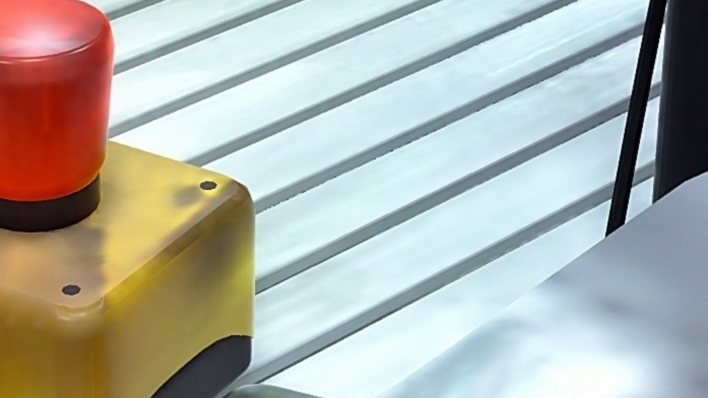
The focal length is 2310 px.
From where the picture was taken, the stop switch @ (4, 300) is about 0.484 m away.
The spot at (510, 357) lies at roughly 0.442 m from the camera.
The spot at (190, 186) appears at a camera distance of 0.525 m.
Between the spot at (672, 170) and the spot at (651, 252), the object deeper in the scene is the spot at (672, 170).
Of the pair the spot at (312, 260) and the spot at (182, 358), the one farther out is the spot at (312, 260).
